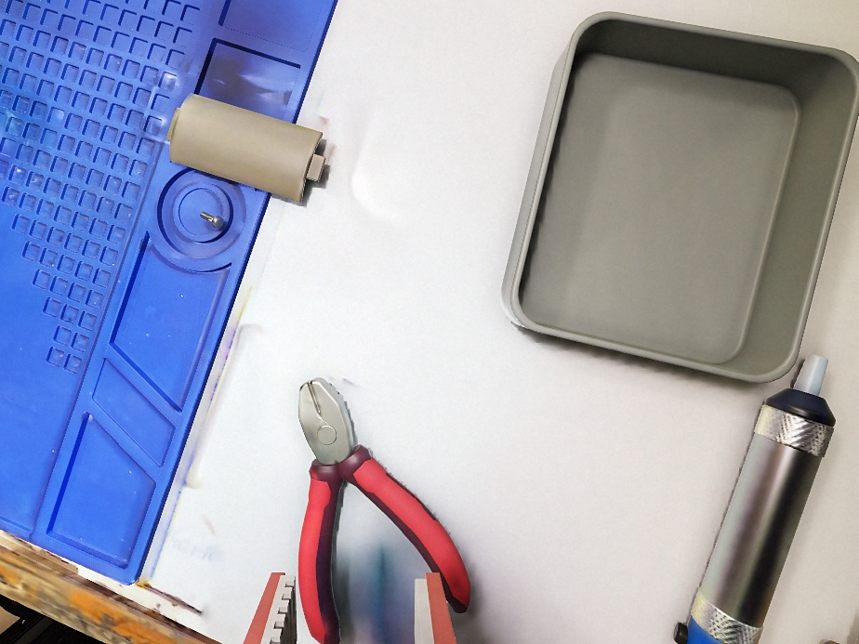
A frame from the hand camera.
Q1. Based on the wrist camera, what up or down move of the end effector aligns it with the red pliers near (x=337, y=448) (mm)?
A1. Up by 18 mm

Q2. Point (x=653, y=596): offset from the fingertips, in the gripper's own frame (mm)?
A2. Right by 113 mm, then down by 39 mm, then forward by 45 mm

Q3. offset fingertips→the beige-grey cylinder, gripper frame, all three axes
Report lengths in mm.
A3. Left by 60 mm, then up by 138 mm, then forward by 75 mm

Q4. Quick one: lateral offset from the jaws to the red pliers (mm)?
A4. Left by 10 mm

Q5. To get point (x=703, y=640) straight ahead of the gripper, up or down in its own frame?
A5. Down

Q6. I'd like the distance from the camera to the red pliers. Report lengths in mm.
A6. About 172 mm

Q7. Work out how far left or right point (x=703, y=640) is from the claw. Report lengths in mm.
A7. Right by 122 mm

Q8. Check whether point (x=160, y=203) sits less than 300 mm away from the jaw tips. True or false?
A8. True

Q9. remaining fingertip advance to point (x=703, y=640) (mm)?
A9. About 29 mm

